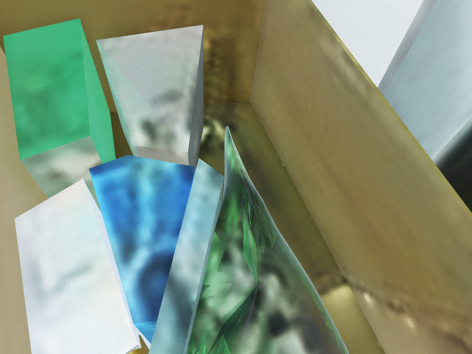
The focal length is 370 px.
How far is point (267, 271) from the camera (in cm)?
16.7
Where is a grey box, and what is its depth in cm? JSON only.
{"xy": [144, 86], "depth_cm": 23.5}
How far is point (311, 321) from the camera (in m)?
0.17
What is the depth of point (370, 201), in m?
0.21
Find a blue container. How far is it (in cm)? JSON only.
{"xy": [181, 291], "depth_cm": 15.8}
